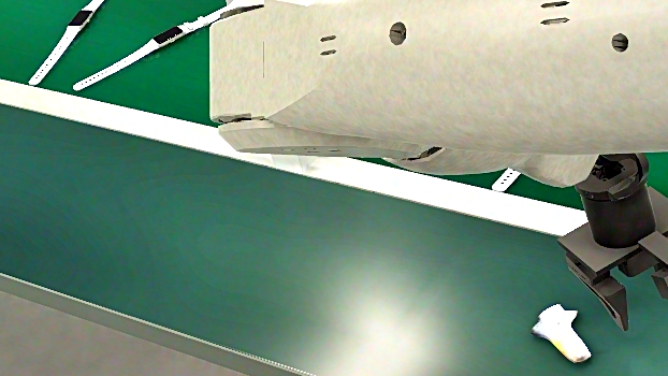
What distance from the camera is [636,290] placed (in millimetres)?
1380

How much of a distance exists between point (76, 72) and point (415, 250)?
2.174 feet

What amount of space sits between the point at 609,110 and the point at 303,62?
0.577ft

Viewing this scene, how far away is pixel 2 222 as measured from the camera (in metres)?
1.68

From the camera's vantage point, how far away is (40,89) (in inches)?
74.46

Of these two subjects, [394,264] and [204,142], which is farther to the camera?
[204,142]

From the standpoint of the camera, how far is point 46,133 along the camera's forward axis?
71.23 inches

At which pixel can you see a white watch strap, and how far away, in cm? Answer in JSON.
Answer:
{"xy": [186, 27], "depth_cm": 193.4}

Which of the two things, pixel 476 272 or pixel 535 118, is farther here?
pixel 476 272

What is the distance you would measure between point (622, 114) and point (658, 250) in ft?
1.99

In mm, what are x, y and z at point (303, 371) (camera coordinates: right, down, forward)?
(-31, 187, 1385)

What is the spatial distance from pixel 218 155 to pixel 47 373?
108.8 centimetres

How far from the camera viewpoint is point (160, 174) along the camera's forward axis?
66.50 inches

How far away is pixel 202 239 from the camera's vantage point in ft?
5.17

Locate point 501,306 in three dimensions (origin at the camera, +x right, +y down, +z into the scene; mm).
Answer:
(172, 122, 1400)

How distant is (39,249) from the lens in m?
1.62

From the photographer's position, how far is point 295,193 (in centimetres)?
160.7

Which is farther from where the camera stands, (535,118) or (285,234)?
(285,234)
